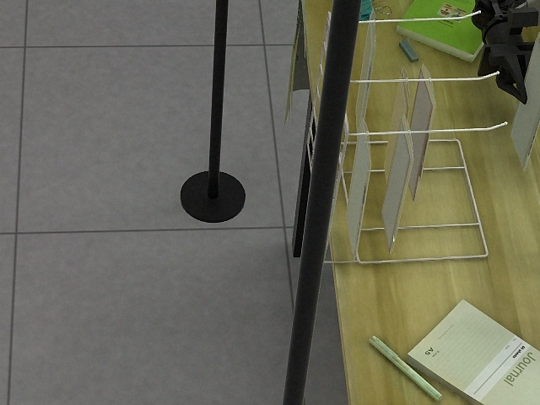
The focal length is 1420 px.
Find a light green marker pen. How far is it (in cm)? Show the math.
Location: (438, 396)
Edge pixels: (396, 360), (440, 399)
Size in the image = sqrt((440 - 396)^2 + (399 - 360)^2) = 59 px
Physical size: about 8.7 cm
Depth = focal length * physical size / size in the image = 1420 * 8.7 / 59 = 209.4 cm
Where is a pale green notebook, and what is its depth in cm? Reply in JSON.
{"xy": [497, 364], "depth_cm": 209.6}
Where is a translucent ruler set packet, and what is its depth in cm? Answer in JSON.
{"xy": [406, 144], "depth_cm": 202.2}
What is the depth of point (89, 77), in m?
3.50
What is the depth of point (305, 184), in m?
2.98
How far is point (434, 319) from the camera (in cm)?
216.2
